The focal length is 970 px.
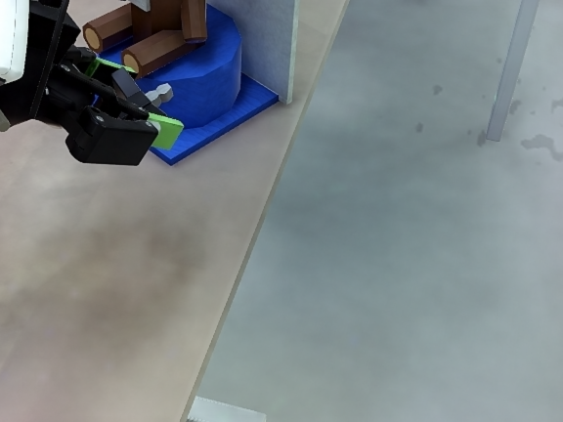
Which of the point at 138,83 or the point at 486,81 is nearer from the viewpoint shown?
the point at 138,83

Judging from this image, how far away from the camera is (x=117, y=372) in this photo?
25.75 inches

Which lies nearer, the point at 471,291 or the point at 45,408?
the point at 45,408

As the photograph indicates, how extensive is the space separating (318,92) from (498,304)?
72.0cm

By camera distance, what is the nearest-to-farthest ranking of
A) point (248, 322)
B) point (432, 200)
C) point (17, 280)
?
point (17, 280)
point (248, 322)
point (432, 200)

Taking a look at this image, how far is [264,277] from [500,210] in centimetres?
54.0

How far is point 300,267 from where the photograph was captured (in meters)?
1.897

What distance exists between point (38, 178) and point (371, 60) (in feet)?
5.622

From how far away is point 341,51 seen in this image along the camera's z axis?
95.72 inches

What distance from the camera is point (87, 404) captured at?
634 mm

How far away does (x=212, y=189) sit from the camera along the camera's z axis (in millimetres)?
790

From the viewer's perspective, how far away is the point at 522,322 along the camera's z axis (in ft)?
5.998

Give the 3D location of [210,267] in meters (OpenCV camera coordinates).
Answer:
(-0.054, 0.042, 0.728)

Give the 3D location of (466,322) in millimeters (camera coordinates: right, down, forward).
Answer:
(346, 209, 1820)

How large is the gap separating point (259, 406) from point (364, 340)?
9.59 inches

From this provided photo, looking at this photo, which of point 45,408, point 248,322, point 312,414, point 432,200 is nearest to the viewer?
point 45,408

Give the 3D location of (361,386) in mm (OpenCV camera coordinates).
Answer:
(140, 308, 1702)

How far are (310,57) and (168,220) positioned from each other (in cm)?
25.7

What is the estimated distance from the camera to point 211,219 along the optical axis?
2.509ft

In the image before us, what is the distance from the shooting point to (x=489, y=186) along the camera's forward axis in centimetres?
209.8

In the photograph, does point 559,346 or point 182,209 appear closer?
point 182,209

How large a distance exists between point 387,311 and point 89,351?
3.983ft

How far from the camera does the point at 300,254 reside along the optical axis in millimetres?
1922
